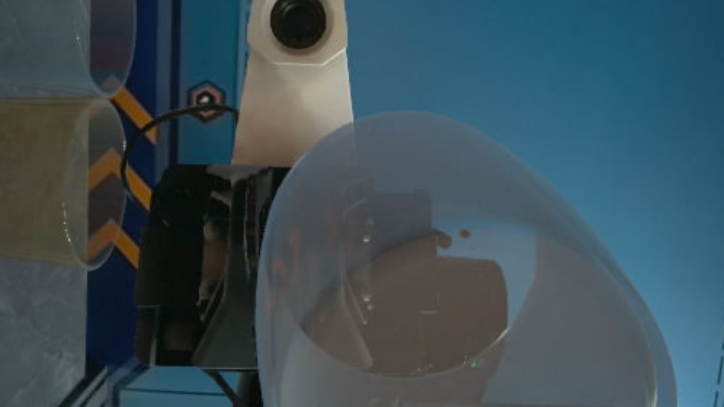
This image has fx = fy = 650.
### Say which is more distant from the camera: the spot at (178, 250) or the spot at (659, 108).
Between the spot at (659, 108) and the spot at (178, 250), the one that lies farther from the camera is the spot at (659, 108).

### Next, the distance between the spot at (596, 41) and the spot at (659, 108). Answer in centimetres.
The estimated distance from the spot at (659, 108) to the spot at (596, 41) is 10.6 cm.

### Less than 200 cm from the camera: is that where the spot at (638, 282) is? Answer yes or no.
yes

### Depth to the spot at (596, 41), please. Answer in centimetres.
Along the camera's viewing axis, the spot at (596, 41) is 72.8 cm out.

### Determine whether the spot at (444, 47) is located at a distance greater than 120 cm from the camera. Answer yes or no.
no

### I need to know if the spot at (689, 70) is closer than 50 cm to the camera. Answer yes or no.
no

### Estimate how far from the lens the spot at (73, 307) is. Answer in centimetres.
The spot at (73, 307) appears at a camera distance of 64.9 cm.

